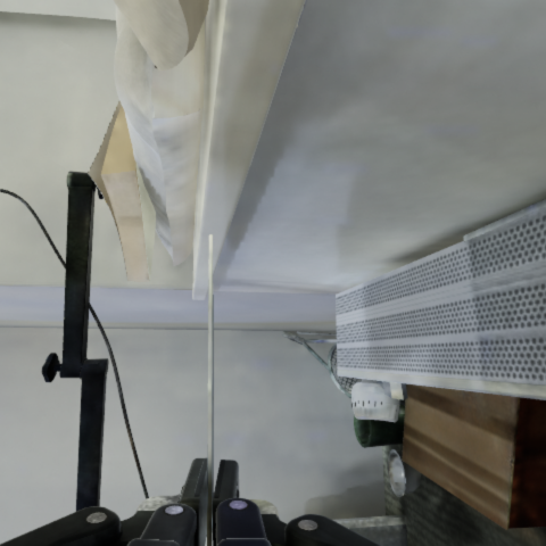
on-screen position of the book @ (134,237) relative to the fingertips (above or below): above
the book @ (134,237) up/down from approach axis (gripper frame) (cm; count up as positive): 12.3
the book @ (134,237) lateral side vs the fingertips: left
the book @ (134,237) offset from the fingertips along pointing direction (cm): 28.1
